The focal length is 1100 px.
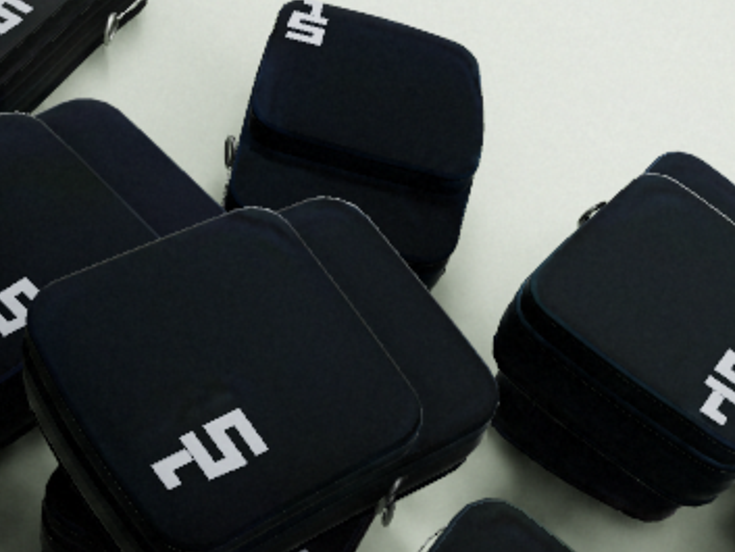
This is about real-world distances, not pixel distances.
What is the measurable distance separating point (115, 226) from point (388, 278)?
0.490 ft

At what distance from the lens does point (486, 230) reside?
0.711 meters

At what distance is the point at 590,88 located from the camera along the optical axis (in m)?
0.812

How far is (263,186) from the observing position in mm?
621

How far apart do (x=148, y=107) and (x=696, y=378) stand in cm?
38.7

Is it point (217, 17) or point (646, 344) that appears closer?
point (646, 344)

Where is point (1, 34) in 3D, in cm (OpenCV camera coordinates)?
(-20.4, -13.5, 63.1)

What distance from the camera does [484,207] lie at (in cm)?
72.2

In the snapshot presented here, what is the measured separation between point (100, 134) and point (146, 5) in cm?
17.3

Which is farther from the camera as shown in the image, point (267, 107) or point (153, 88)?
point (153, 88)

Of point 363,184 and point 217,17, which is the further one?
point 217,17

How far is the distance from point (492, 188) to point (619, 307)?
22.6 centimetres

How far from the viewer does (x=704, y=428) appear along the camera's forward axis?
19.55 inches

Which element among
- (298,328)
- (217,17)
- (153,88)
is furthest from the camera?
(217,17)

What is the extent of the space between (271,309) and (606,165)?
0.376 metres

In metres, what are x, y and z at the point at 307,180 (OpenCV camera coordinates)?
(-0.034, -0.055, 0.632)

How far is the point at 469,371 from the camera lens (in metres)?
0.499

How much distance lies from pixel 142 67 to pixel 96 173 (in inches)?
5.72

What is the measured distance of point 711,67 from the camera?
857mm

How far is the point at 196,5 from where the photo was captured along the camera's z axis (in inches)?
30.38

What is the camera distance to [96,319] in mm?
450

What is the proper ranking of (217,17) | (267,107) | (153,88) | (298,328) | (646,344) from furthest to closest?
(217,17), (153,88), (267,107), (646,344), (298,328)

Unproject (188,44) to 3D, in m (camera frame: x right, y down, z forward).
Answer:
(-0.119, -0.154, 0.748)
